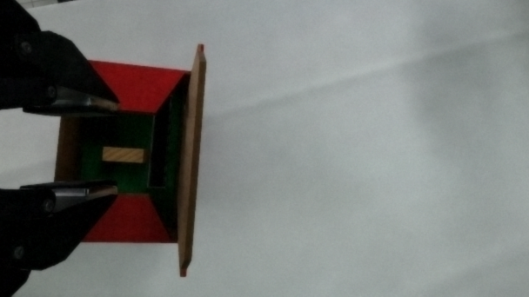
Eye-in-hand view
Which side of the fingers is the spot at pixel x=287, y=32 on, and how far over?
6.1 centimetres to the right

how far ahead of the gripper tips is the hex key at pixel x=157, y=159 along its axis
8.9 centimetres

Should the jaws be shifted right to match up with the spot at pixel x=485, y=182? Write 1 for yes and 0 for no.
1

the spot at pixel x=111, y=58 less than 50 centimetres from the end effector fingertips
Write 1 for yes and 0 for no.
1

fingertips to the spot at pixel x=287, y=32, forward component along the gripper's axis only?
25.8 centimetres

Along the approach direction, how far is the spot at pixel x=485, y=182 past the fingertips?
33.9 centimetres

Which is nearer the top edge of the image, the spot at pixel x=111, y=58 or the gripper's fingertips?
the spot at pixel x=111, y=58

